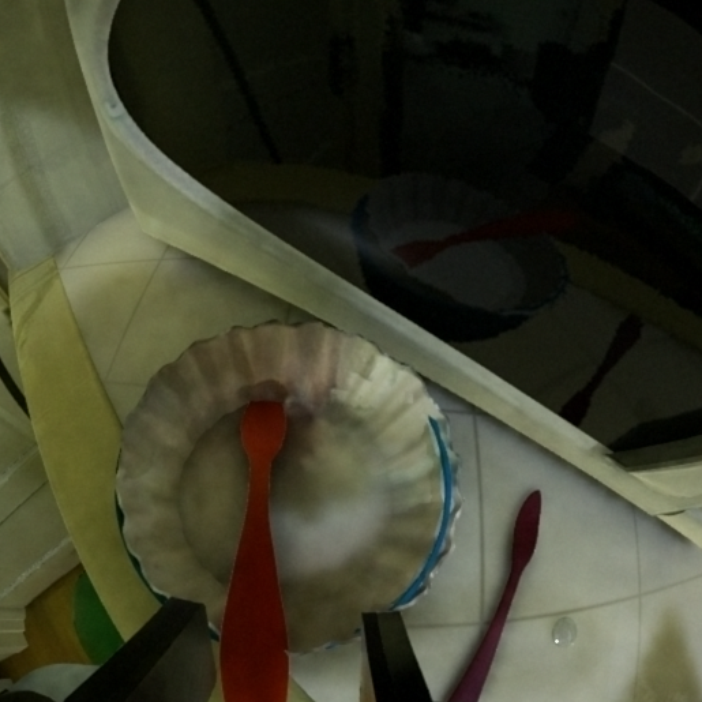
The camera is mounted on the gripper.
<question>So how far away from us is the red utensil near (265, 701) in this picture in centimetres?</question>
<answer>approx. 6.2 cm</answer>
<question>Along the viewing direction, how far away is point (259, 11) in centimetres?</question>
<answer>approx. 7.4 cm</answer>
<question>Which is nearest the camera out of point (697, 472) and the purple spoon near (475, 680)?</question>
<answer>point (697, 472)</answer>
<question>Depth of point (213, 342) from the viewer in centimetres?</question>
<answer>approx. 12.7 cm</answer>
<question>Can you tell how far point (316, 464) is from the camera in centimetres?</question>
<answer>approx. 14.7 cm</answer>
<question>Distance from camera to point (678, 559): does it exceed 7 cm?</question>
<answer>yes</answer>
